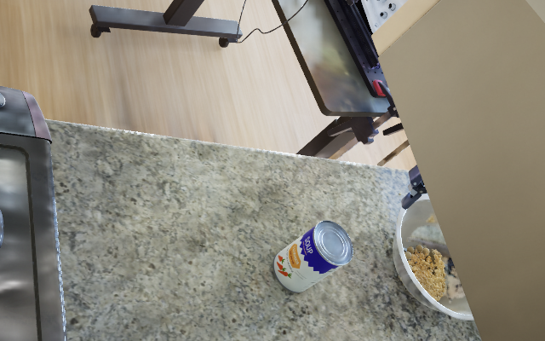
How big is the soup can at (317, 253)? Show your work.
True size ~ 13.4 cm
Edge pixels: (277, 280), (347, 233)
Size in the image = sqrt((347 - 277)**2 + (280 - 233)**2) = 84 px
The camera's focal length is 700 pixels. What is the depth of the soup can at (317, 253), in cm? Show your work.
Depth = focal length * true size / size in the image = 700 * 13.4 / 84 = 111.7 cm
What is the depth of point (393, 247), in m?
1.262
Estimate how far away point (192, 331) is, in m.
0.975
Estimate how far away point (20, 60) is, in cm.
213.9
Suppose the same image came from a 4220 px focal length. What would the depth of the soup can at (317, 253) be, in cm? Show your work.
Depth = focal length * true size / size in the image = 4220 * 13.4 / 84 = 673.2 cm
